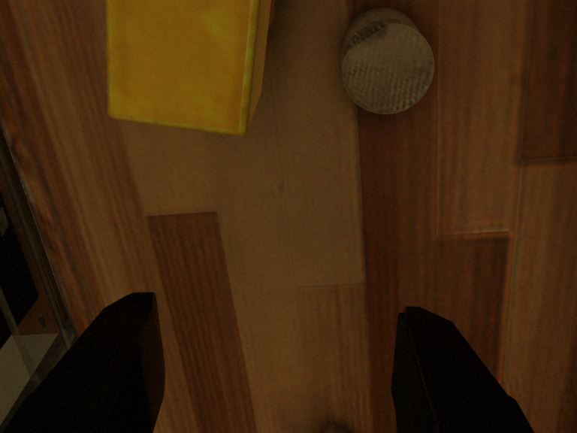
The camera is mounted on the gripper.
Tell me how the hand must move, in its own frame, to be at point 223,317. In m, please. The gripper should go 0.027 m left, 0.078 m down and 0.114 m forward.
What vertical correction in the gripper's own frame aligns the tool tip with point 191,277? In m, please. The gripper's vertical error to point 191,277, expressed in its own frame, is 0.056 m down.
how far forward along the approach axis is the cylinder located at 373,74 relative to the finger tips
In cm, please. 7.9 cm from the fingertips.
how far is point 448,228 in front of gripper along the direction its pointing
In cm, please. Point 448,228: 10.8 cm.
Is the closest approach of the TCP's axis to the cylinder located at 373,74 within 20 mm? No.
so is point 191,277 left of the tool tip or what Yes.
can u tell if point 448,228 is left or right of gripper Going by the photo, right.
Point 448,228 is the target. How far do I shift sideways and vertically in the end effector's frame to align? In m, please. Go 0.068 m right and 0.028 m down.
